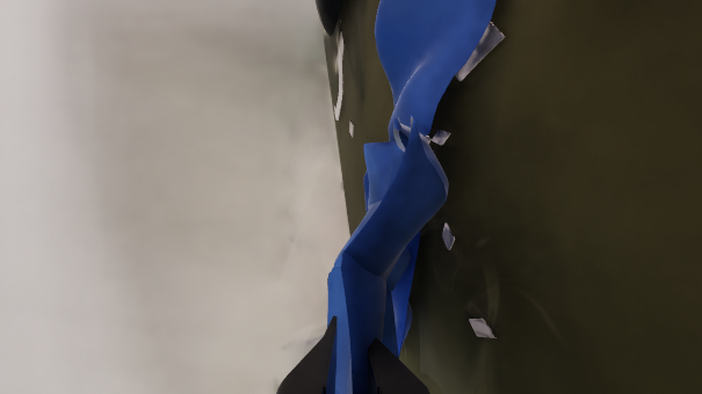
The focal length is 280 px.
In the depth comparison of the plain blue fabric at (395, 199) and the offcut at (484, 328), the closer one is the plain blue fabric.
In camera coordinates, the surface at (383, 249) has a depth of 17 cm.
The camera is separated from the surface at (410, 174) by 17 cm.
In camera coordinates, the surface at (388, 328) has a depth of 30 cm.
Of the surface at (338, 293) and the surface at (427, 198), the more distant from the viewpoint is the surface at (338, 293).
The surface at (327, 333) lies at roughly 17 cm from the camera.
From the plain blue fabric at (395, 199) to the offcut at (484, 328) it is 18 cm.
